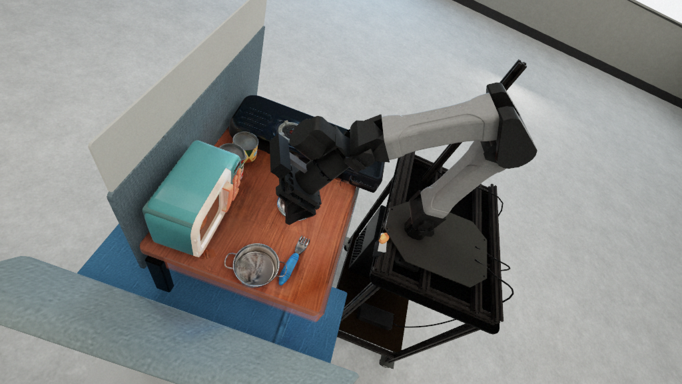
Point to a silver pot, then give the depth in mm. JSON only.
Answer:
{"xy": [256, 270], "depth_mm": 722}

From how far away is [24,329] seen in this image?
1.508ft

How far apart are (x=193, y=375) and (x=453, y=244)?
2.098 ft

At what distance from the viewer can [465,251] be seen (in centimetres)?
83.4

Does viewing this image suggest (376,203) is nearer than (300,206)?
No

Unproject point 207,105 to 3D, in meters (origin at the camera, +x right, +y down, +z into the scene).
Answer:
(-0.316, -0.204, 0.760)

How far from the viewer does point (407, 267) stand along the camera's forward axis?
31.07 inches

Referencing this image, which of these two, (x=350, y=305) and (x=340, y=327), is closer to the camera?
(x=350, y=305)

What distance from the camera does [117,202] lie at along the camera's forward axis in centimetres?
54.7

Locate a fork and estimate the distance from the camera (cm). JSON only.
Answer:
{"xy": [290, 266], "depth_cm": 73.4}

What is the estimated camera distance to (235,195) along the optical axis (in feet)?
2.551

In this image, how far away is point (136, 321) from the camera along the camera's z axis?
524mm

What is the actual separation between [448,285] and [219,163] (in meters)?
0.636

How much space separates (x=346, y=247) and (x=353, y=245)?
0.129m

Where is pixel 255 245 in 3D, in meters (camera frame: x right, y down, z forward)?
(-0.194, 0.121, 0.728)

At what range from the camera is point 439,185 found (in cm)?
68.3

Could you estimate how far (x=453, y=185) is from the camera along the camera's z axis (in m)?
0.646

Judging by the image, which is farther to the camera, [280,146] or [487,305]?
[487,305]

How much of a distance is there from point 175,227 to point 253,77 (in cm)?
61.2
